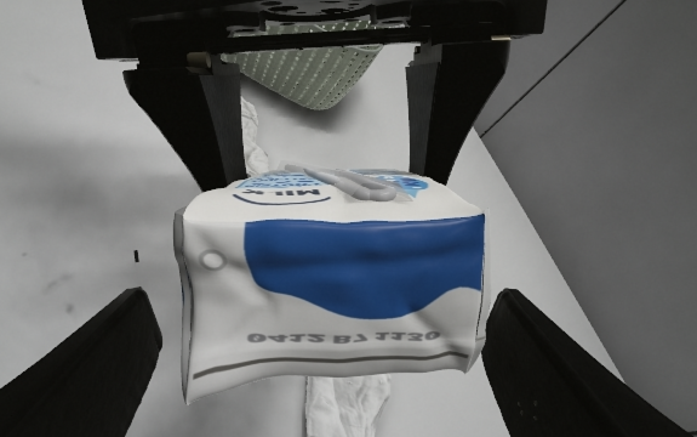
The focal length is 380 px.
[request] At what distance from the camera does the point at x=86, y=11 appear?
[reply] ~114 mm
[request] i need the depth for the point at x=695, y=157
[reply] ~360 mm
[request] What's the distance from my viewpoint to the point at x=263, y=46?
[reply] ~126 mm
[request] In this image, is the point at x=621, y=26 over 200 mm away from the camera?
[reply] Yep
[request] How far off is the point at x=218, y=170 from whoever took this picture?
[reply] ~126 mm
